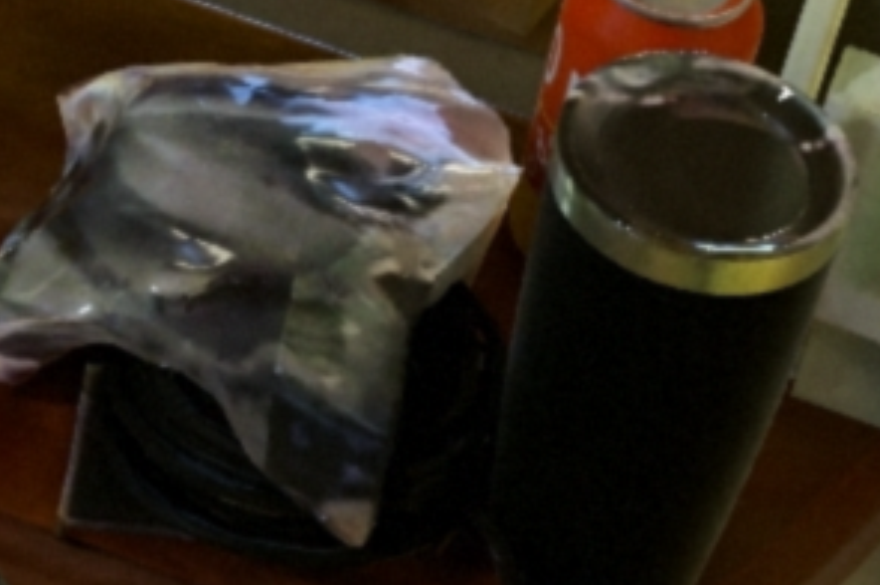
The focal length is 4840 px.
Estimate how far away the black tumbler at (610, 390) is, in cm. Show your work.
Actual span: about 8.0 cm
Edges: (507, 359), (763, 437)
Span in the image = sqrt((763 - 507)^2 + (437 - 359)^2) = 268 px
Distance from the camera = focal length * actual span / span in the image = 4840 * 8.0 / 268 = 144.5 cm
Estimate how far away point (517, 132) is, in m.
1.660
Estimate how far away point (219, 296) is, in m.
1.461
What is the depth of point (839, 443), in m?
1.575
